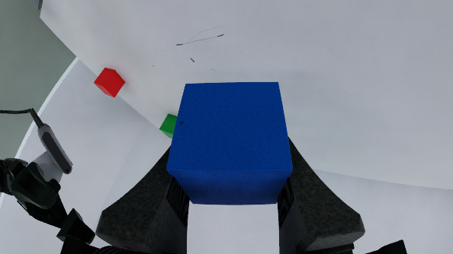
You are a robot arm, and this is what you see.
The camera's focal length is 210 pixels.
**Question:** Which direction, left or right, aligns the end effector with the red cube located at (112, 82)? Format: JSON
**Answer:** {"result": "left"}

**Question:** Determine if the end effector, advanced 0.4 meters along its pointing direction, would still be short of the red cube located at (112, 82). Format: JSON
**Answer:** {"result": false}

